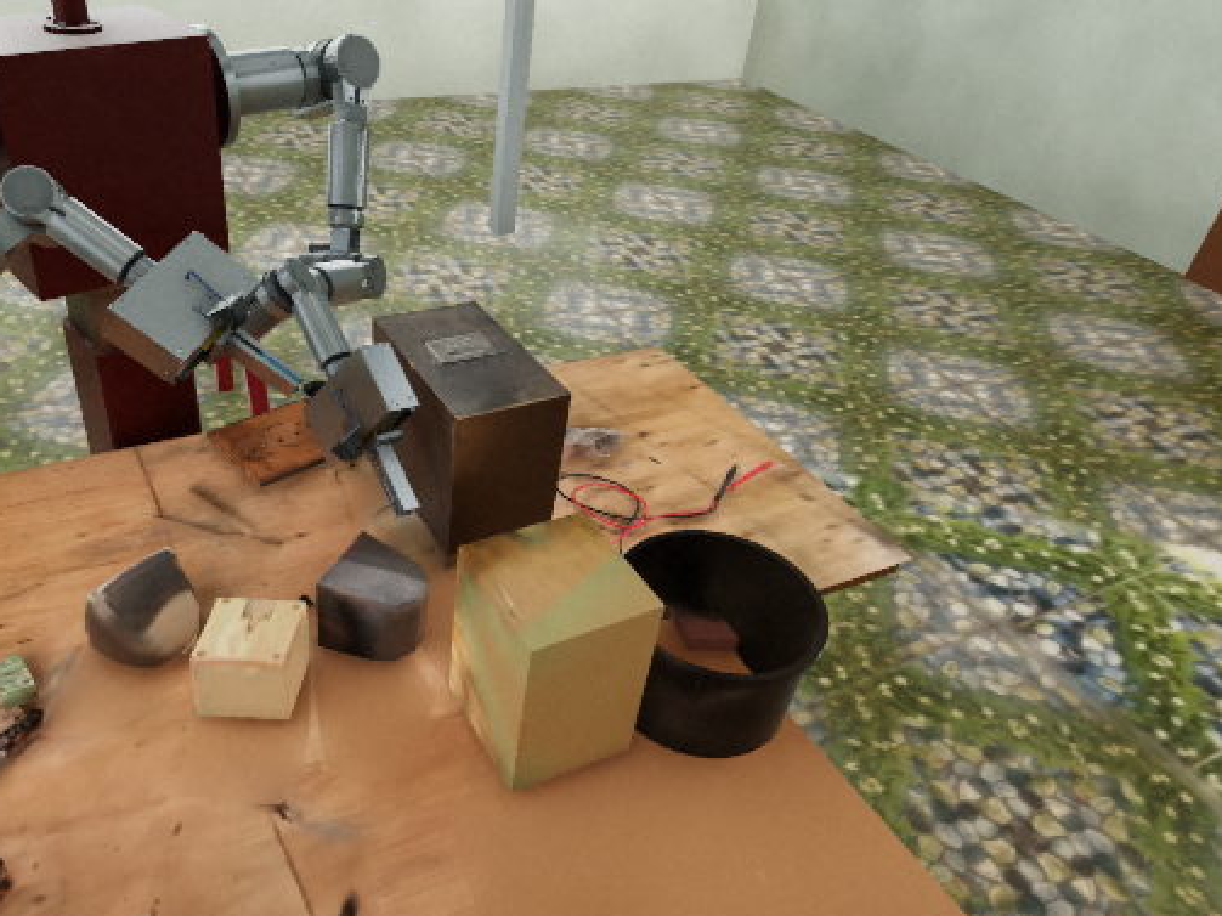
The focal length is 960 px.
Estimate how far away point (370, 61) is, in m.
1.35
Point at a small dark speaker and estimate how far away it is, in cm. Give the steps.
Position in the image: (125, 608)
Edges: (92, 647), (194, 589)
Span in pixels = √((194 − 92)² + (647 − 589)²) = 117 px
Physical span ≈ 12.9 cm
Depth = focal length × physical span ÷ span in pixels = 960 × 12.9 ÷ 117 = 105.8 cm
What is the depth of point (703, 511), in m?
1.35
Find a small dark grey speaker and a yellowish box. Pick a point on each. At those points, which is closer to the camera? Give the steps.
Small dark grey speaker: pixel (377, 586), depth ≈ 105.4 cm
Yellowish box: pixel (538, 703), depth ≈ 89.7 cm
Depths: 89.7 < 105.4
Closer: yellowish box
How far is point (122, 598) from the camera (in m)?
1.01
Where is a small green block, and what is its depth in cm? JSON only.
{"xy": [18, 676], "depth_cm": 101.2}
